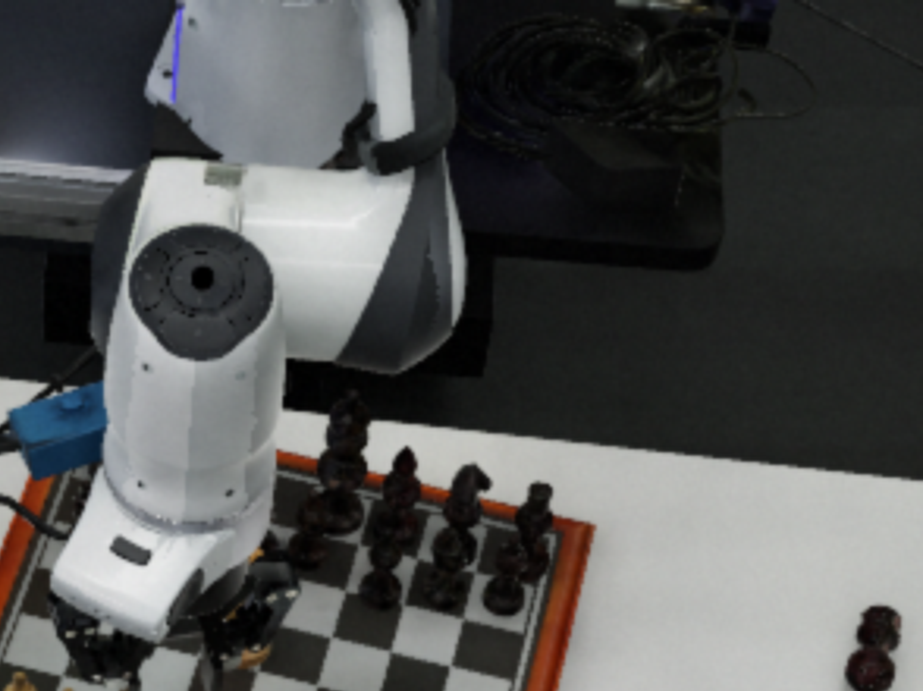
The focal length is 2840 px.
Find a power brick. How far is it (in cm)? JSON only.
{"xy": [623, 186], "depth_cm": 198.5}
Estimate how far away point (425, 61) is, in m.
1.381
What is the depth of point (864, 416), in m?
2.952
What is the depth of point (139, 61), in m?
2.075
